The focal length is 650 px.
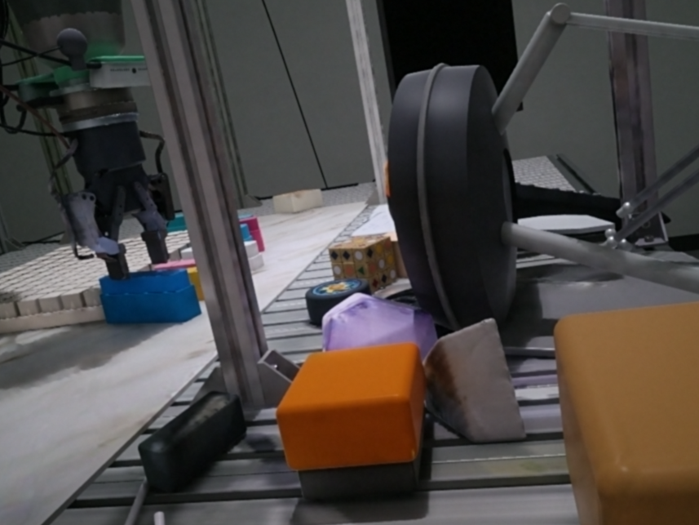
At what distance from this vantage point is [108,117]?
2.307 ft

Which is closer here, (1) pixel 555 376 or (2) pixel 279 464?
(2) pixel 279 464

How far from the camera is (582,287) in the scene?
604mm

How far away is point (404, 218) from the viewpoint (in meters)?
0.479

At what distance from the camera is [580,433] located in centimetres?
22.9

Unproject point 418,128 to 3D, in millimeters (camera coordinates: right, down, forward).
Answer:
(51, -98, 476)

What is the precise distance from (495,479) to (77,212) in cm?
53.3

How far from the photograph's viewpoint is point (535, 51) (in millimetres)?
495

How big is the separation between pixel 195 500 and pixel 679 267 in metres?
0.377

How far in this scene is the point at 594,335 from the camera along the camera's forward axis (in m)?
0.285

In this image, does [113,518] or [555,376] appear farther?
[555,376]

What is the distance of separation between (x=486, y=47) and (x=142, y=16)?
4.421 ft

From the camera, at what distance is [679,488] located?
180 millimetres

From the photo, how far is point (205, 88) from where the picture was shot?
1.524 feet

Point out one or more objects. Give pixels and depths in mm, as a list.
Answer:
- power adapter [196, 442]: 410 mm
- grey angular wedge [467, 362]: 391 mm
- long blue building block [157, 295]: 753 mm

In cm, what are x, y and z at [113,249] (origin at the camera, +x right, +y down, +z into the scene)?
(-25.9, -1.4, 72.2)

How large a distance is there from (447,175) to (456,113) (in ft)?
0.167

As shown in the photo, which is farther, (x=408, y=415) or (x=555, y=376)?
(x=555, y=376)
